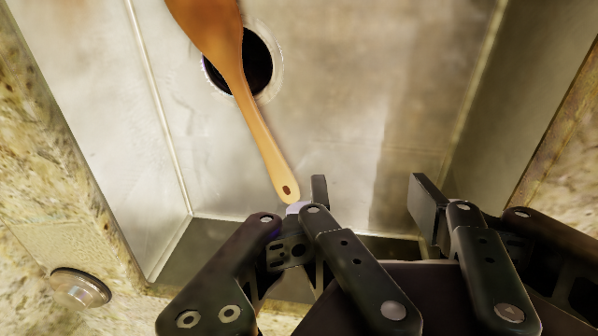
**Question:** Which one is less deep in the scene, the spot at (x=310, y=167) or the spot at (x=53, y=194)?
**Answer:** The spot at (x=53, y=194)

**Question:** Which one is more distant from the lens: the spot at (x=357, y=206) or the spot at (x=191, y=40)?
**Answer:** The spot at (x=357, y=206)

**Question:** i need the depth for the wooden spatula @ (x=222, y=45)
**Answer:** 34.6cm

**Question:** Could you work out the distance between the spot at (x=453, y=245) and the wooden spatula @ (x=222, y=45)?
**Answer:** 32.7cm

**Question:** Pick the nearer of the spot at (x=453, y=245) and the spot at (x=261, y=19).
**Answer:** The spot at (x=453, y=245)

